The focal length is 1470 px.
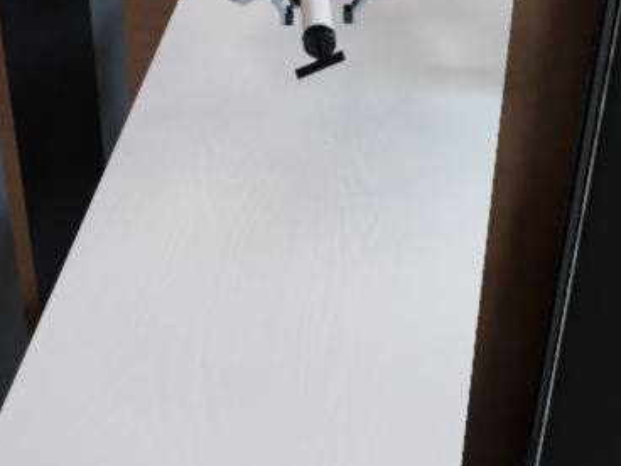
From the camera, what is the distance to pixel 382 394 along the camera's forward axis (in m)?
1.507

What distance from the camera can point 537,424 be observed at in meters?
2.304

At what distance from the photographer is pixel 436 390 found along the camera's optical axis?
1.512 meters

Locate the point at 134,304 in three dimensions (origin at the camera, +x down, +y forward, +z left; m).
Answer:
(0.078, 1.597, 0.191)

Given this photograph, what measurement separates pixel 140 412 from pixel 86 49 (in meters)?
0.796

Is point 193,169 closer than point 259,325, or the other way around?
point 259,325

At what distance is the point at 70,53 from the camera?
213.5 cm

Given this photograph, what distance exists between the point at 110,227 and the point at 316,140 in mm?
289

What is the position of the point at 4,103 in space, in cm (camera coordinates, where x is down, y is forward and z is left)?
(-27.4, 312.5, 65.1)

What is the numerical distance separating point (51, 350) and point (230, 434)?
0.222m

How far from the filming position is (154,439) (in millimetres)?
1457

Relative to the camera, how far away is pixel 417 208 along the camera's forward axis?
1725 millimetres

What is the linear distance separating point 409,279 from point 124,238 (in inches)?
12.89

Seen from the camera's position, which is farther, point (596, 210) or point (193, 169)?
point (193, 169)

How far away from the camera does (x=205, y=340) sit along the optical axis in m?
1.559

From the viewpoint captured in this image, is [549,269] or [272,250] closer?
[272,250]

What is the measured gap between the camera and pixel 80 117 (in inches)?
87.05

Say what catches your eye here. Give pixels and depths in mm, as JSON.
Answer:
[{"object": "white air pump", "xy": [323, 41], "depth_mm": 1681}]
